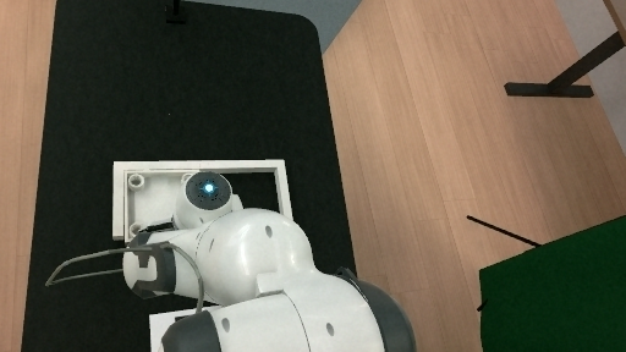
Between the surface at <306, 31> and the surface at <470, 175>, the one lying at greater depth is the surface at <470, 175>.
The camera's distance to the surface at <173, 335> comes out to 0.35 meters.
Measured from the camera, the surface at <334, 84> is 2.30 meters away.
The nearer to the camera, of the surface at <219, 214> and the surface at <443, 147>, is the surface at <219, 214>.
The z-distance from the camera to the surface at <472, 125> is 2.49 meters.
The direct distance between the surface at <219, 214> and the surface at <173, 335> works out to 0.37 meters.
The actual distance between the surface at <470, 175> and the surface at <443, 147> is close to 0.19 meters.
